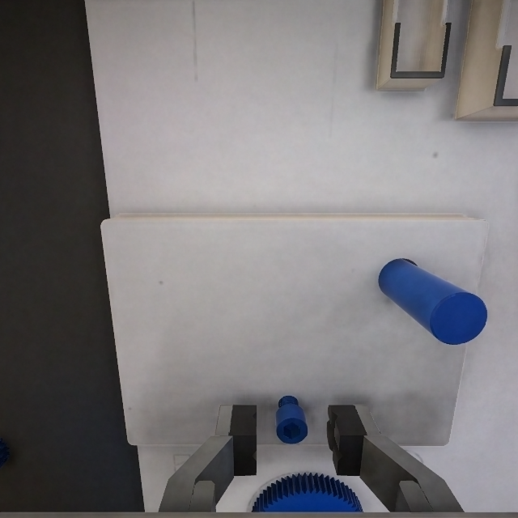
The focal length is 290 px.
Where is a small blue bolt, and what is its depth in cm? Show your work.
Pixel: (295, 431)
Edge pixels: (275, 421), (305, 418)
Span in the image = √((305 - 275)² + (421 - 418)²) = 30 px
Real span ≈ 1.2 cm
Distance from the camera = focal length × real span / span in the image = 290 × 1.2 / 30 = 11.6 cm
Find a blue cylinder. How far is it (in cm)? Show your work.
Pixel: (421, 291)
Edge pixels: (378, 278), (482, 330)
Span in the image = √((482 - 378)² + (330 - 278)²) = 116 px
Real span ≈ 3.9 cm
Distance from the camera = focal length × real span / span in the image = 290 × 3.9 / 116 = 9.8 cm
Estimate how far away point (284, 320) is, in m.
0.12
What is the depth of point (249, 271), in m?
0.12
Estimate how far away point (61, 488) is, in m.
0.17
